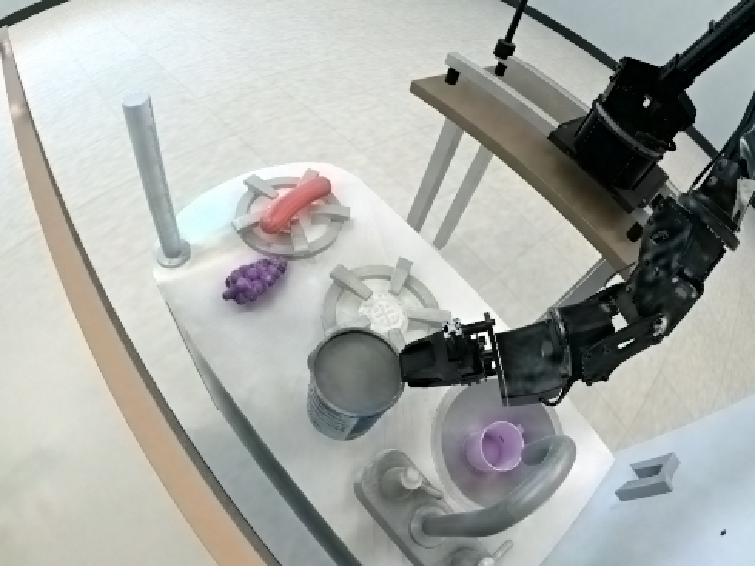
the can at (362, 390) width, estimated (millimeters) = 63
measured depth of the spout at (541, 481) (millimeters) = 208
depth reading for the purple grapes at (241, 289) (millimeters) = 386
